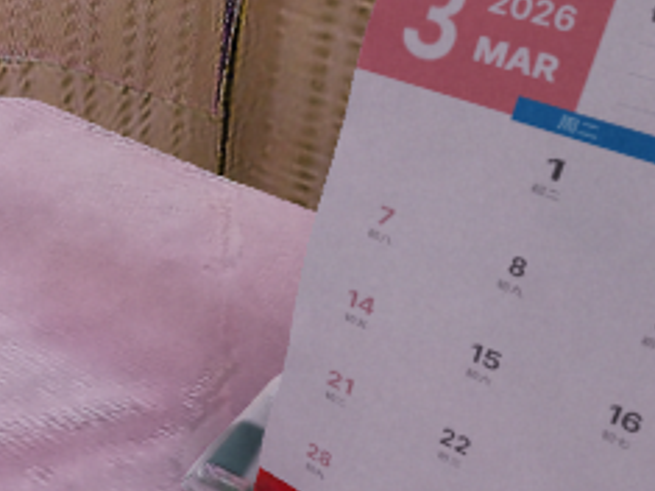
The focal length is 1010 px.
camera-to-point at (391, 107) distance ... 20.9 centimeters
range to the point at (628, 82) ... 19.1 centimeters
the point at (478, 481) / the point at (391, 107) distance ... 8.1 centimeters
farther object (the point at (282, 414) | the point at (617, 344)) ... the point at (282, 414)
Euclidean the point at (592, 283)–the point at (617, 344) ... 1.3 centimeters
the point at (478, 481) z distance from camera ... 22.0 centimeters
depth of the point at (360, 266) ... 22.1 centimeters
